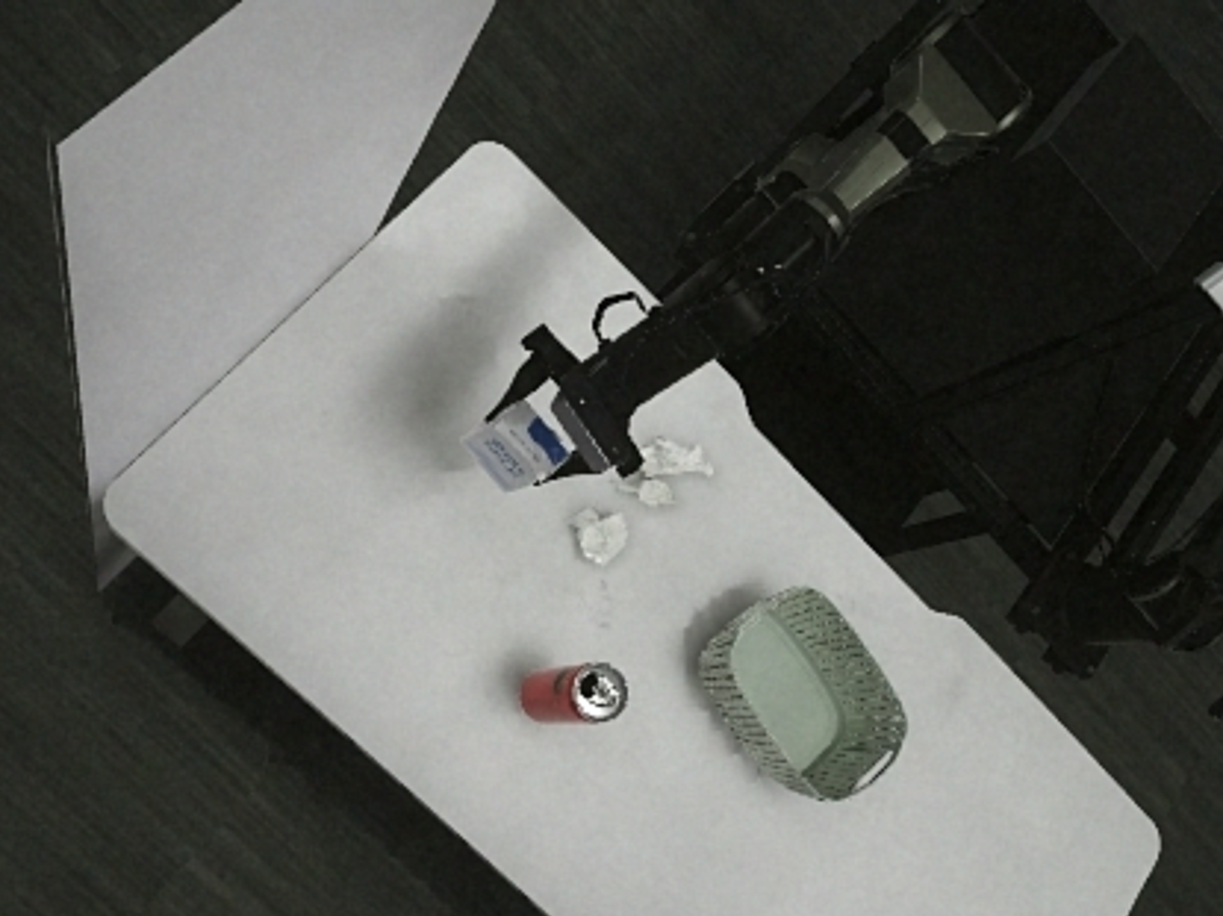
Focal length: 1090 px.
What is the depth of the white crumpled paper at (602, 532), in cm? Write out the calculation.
Physical size ≈ 6.2 cm
Edge pixels: (579, 509), (620, 550)
Size in the image = √((620 − 579)² + (550 − 509)²) = 58 px
Distance = focal length × physical size ÷ size in the image = 1090 × 6.2 ÷ 58 = 116.5 cm
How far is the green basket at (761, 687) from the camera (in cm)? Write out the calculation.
Physical size ≈ 17.0 cm
Edge pixels: (739, 744), (872, 656)
Size in the image = √((872 − 739)² + (744 − 656)²) = 159 px
Distance = focal length × physical size ÷ size in the image = 1090 × 17.0 ÷ 159 = 116.5 cm
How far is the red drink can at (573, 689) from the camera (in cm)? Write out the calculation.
Physical size ≈ 5.4 cm
Edge pixels: (573, 665), (573, 723)
Size in the image = 723 − 665 = 58 px
Distance = focal length × physical size ÷ size in the image = 1090 × 5.4 ÷ 58 = 101.5 cm
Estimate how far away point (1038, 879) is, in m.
1.30
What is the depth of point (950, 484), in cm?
138.0
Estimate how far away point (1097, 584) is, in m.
1.29
